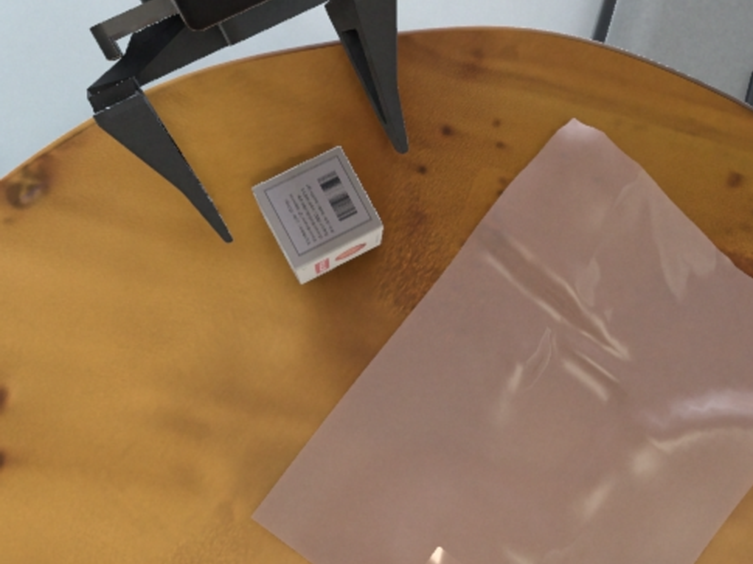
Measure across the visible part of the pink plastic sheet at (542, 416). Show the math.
Actual span ≈ 18.4 cm
Edge pixels: (411, 313), (706, 545)
Span in the image = sqrt((706 - 411)^2 + (545 - 313)^2) = 375 px
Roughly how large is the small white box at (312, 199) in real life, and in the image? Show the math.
Actual span ≈ 5.3 cm
Edge pixels: (296, 166), (344, 262)
Span in the image = sqrt((344 - 296)^2 + (262 - 166)^2) = 107 px
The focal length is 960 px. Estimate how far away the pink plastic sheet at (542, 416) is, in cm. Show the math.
Depth = focal length * actual span / span in the image = 960 * 18.4 / 375 = 47.1 cm
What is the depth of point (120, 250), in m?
0.459
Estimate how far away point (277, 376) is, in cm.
46.0
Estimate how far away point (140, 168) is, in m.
0.466
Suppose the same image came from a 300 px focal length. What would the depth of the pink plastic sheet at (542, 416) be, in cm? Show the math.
Depth = focal length * actual span / span in the image = 300 * 18.4 / 375 = 14.7 cm
